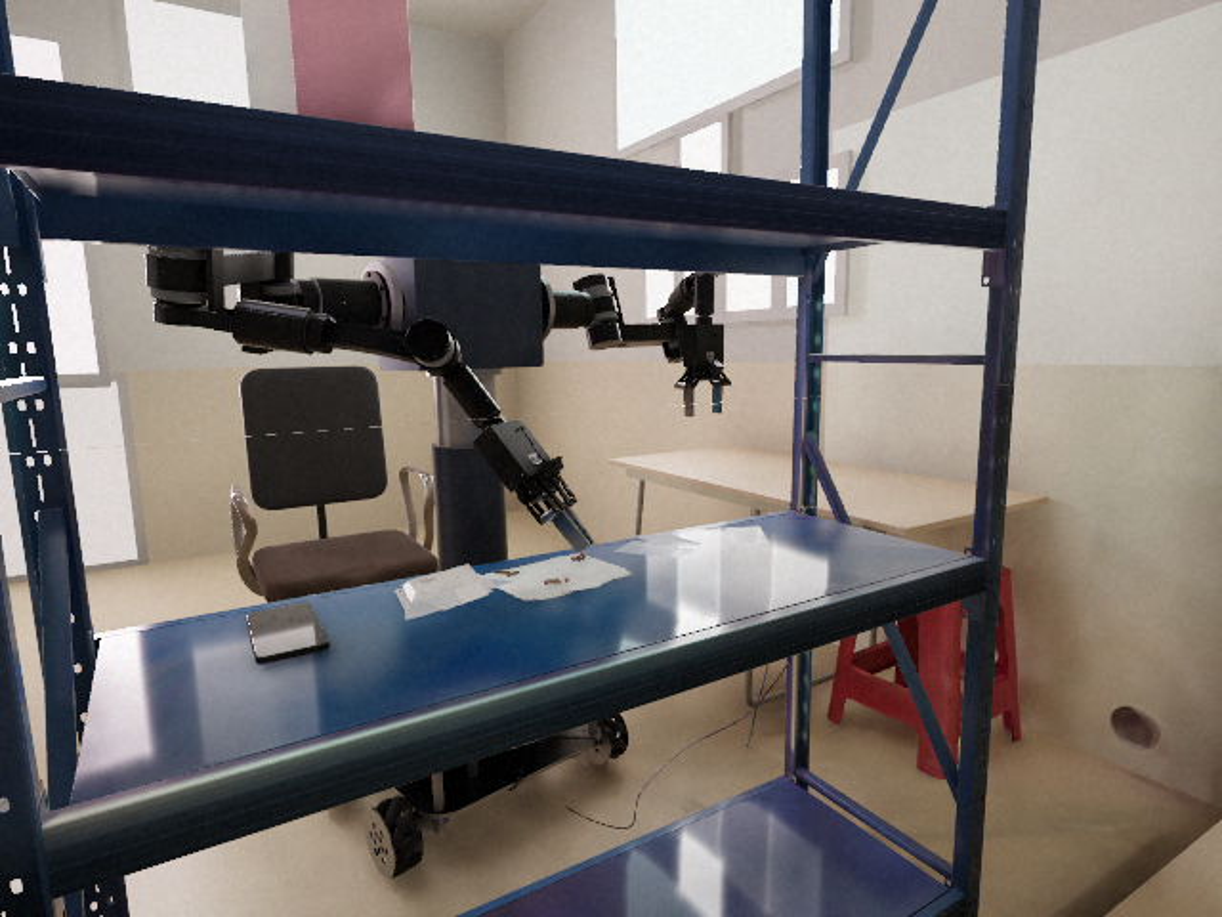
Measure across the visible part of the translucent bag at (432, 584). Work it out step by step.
Real size ≈ 9.1 cm
Edge pixels: (406, 593), (475, 572)
Apparent size = √((475 - 406)² + (593 - 572)²) = 72 px
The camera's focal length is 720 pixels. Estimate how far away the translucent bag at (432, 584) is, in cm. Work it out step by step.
Distance = focal length × real size / apparent size = 720 × 9.1 / 72 = 91.0 cm
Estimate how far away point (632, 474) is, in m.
2.516
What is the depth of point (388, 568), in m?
2.048
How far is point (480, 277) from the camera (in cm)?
148.6
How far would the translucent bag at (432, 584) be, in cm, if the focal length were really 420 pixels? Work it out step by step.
Distance = focal length × real size / apparent size = 420 × 9.1 / 72 = 53.1 cm
